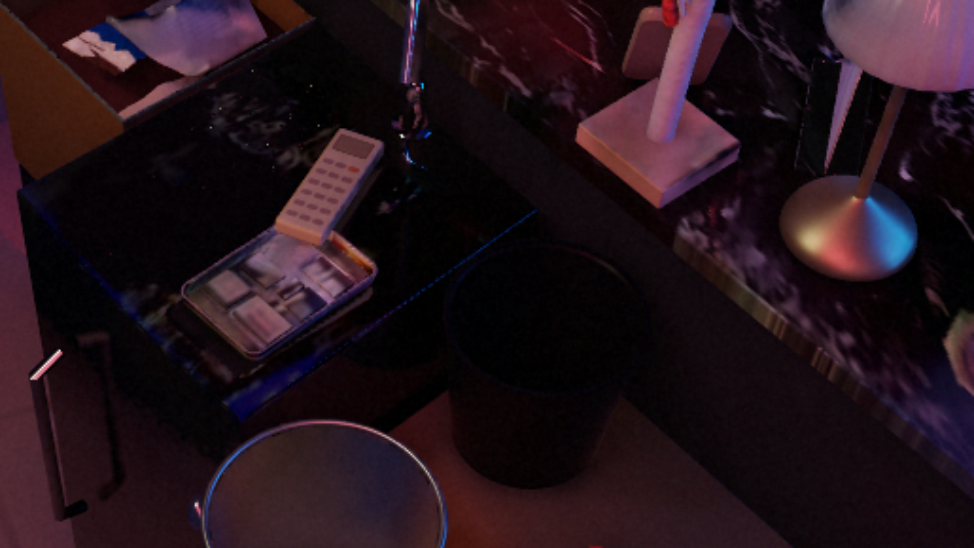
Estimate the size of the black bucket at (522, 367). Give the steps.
True size: about 22.2 cm
Edges: (546, 238), (546, 487)
Size in the image = 487 - 238 = 249 px
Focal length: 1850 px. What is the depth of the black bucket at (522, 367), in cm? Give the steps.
Depth = focal length * true size / size in the image = 1850 * 22.2 / 249 = 164.9 cm
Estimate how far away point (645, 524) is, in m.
1.669
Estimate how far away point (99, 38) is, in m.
1.773
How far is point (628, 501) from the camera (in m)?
1.682
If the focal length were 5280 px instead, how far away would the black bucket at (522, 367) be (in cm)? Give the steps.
Depth = focal length * true size / size in the image = 5280 * 22.2 / 249 = 470.7 cm
